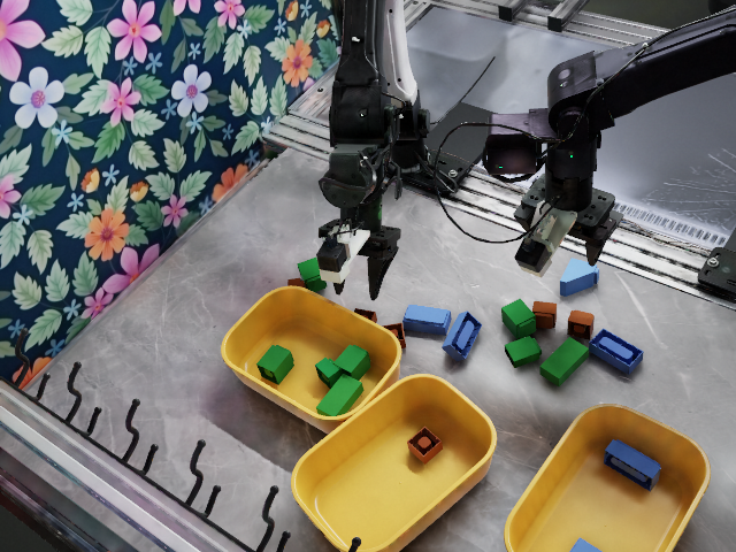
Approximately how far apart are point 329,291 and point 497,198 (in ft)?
1.048

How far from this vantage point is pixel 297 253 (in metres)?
1.399

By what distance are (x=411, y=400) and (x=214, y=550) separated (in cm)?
53.2

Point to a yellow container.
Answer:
(335, 482)

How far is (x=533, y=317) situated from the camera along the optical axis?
3.931ft

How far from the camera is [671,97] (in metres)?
1.519

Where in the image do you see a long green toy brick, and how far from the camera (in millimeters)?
(338, 399), 1162 millimeters

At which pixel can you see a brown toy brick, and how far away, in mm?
(419, 443), 1099 mm

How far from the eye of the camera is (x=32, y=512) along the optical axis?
47.15 inches

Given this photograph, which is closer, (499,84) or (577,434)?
(577,434)

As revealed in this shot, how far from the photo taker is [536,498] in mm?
1012

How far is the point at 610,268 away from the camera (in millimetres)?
1274

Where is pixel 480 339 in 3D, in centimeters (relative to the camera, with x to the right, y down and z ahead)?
(16.0, 9.1, 122.5)

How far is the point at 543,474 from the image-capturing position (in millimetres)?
1001

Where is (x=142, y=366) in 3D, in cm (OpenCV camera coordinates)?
(-33.9, 13.5, 129.1)

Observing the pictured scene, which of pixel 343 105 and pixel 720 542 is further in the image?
pixel 343 105

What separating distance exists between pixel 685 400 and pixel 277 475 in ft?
1.764

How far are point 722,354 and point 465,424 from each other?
0.358 metres

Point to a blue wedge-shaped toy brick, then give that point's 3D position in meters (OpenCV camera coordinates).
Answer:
(581, 276), at (0.305, 0.001, 1.229)

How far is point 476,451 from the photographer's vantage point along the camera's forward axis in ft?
3.619

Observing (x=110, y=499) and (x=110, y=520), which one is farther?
(x=110, y=520)
